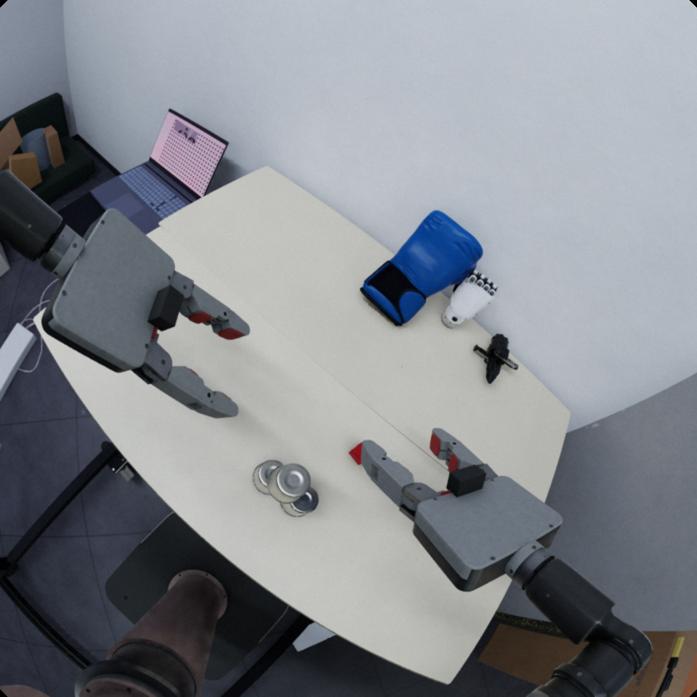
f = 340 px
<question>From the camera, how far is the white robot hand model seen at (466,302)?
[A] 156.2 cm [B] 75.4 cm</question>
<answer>[B]</answer>
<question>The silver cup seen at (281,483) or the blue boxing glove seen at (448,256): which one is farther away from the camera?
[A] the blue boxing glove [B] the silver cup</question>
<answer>[A]</answer>
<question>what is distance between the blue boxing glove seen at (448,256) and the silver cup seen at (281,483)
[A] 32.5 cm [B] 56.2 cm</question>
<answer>[B]</answer>
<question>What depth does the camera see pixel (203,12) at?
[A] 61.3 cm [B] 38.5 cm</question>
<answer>[A]</answer>
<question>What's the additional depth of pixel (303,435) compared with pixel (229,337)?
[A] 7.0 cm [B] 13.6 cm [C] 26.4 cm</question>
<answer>[B]</answer>
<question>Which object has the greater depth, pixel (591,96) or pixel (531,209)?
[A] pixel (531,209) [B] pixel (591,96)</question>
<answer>[A]</answer>
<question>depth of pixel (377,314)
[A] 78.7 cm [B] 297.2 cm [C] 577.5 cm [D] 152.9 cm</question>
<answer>[A]</answer>
